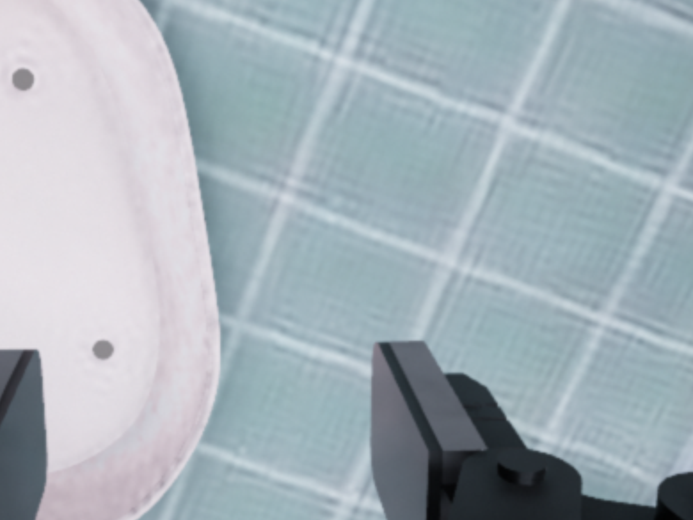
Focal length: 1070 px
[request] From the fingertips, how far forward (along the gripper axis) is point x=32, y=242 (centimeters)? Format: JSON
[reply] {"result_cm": 13.5}
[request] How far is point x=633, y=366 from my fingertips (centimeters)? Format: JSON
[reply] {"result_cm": 18.9}
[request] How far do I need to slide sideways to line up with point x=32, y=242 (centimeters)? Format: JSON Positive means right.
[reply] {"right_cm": -4.6}
